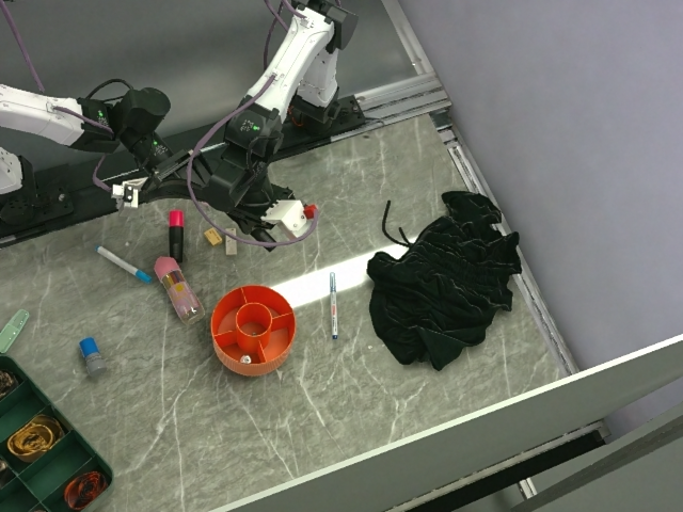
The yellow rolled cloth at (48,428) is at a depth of 5.2 ft.
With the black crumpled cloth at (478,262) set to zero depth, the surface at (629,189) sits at -1.1 ft.
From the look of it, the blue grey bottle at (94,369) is 5.3 ft from the camera.
